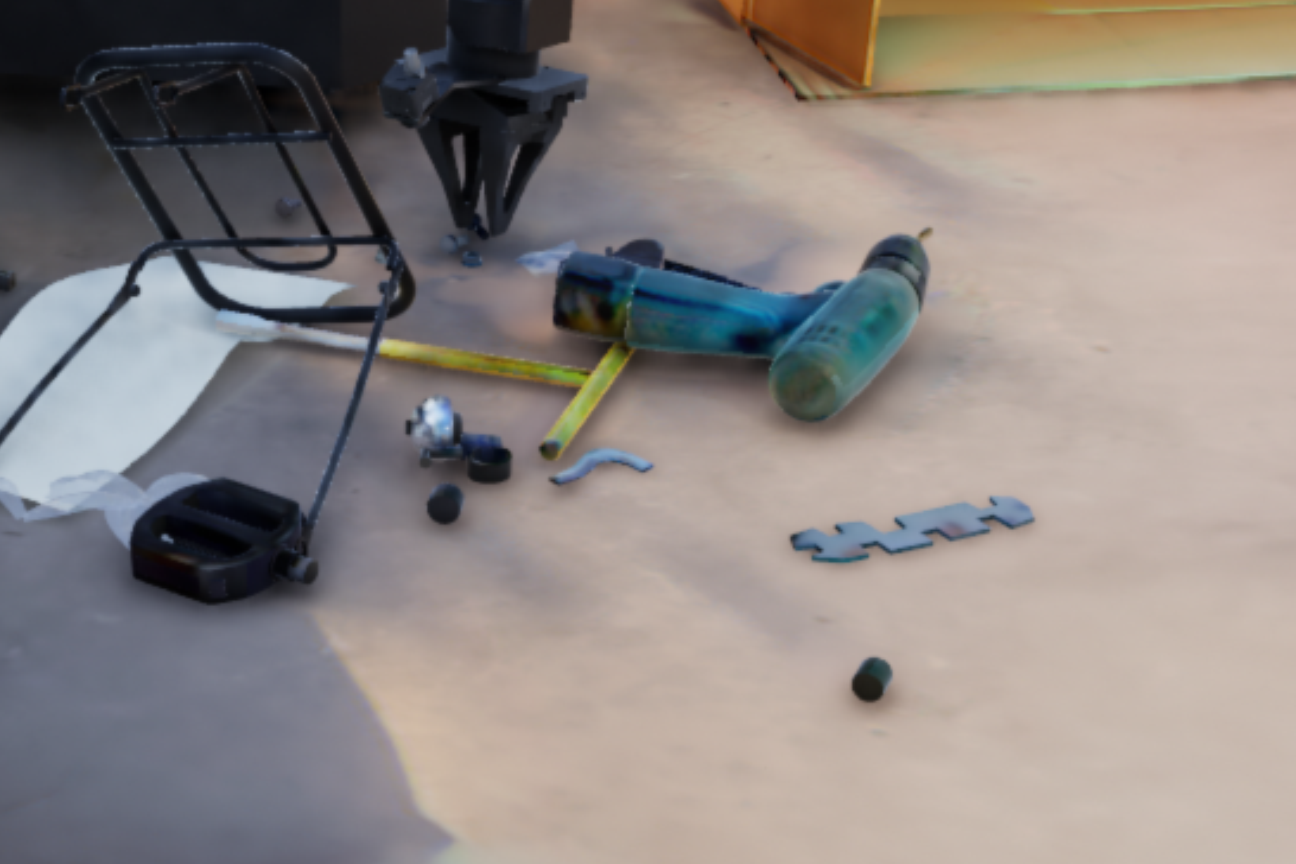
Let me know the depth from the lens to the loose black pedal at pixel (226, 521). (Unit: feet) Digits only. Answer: 4.6
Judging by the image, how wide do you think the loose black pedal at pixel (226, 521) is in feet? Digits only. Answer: 0.3
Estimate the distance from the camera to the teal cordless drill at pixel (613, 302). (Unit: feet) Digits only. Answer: 5.3
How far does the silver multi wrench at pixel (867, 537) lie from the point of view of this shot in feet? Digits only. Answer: 4.7
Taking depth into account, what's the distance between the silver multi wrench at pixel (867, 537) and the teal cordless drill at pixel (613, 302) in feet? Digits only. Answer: 0.8
